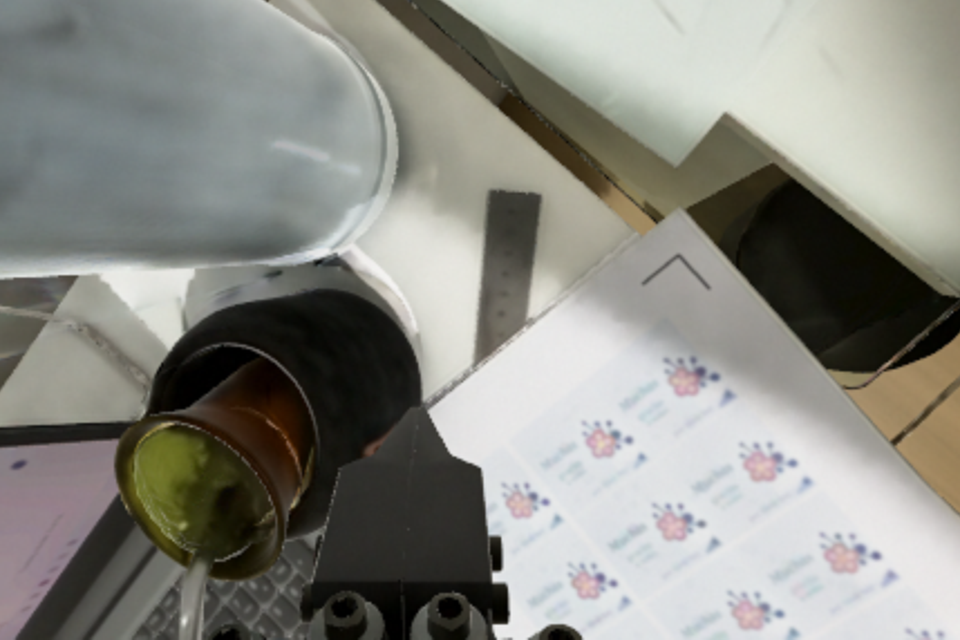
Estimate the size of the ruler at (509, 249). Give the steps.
Physical size ≈ 7.8 cm
Edges: (499, 351), (515, 192)
Apparent size = sqrt((515 - 499)^2 + (351 - 192)^2) = 160 px
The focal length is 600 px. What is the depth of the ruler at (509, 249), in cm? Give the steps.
Distance from the camera = focal length * physical size / apparent size = 600 * 7.8 / 160 = 29.2 cm
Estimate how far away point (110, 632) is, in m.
0.358
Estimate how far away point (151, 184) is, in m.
0.154
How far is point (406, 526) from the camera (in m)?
0.090
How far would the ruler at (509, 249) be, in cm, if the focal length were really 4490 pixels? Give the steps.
Distance from the camera = focal length * physical size / apparent size = 4490 * 7.8 / 160 = 218.9 cm
